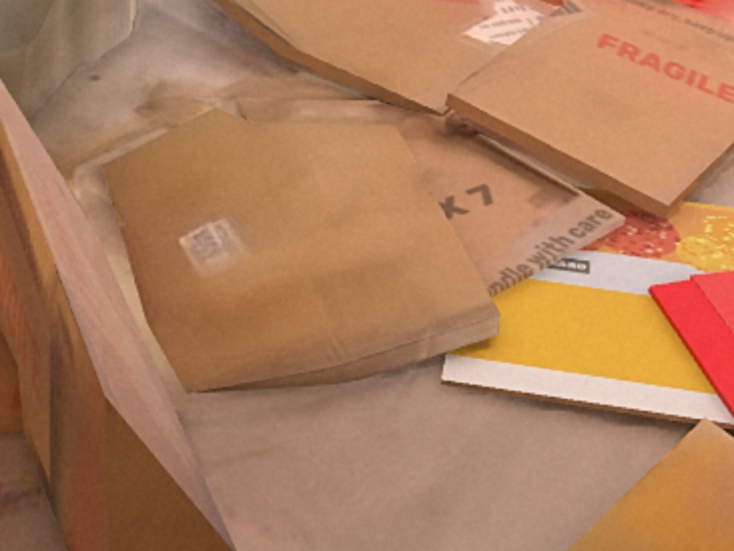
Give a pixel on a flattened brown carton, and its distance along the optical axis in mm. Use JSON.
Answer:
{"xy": [616, 83], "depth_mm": 1305}

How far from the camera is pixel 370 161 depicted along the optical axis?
1131 mm

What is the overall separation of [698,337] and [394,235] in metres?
0.247

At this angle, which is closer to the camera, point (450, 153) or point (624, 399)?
point (624, 399)

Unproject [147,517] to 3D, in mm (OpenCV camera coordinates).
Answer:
(-112, 123, 676)

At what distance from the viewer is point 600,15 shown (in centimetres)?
142.8

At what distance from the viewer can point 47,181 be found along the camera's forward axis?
0.872m

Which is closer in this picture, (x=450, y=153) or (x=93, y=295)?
(x=93, y=295)

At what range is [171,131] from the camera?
1172mm

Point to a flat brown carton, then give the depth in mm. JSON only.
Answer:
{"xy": [209, 247], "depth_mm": 1053}

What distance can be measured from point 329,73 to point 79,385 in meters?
0.673

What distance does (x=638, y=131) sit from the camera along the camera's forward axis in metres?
1.233

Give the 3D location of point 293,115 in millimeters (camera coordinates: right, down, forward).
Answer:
(-67, -147, 1234)

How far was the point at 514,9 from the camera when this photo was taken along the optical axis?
1472 millimetres

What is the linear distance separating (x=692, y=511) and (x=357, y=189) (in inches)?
15.76

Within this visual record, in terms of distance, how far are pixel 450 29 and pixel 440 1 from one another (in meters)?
0.042

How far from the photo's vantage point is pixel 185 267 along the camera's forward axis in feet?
3.399

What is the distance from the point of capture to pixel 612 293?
42.16 inches
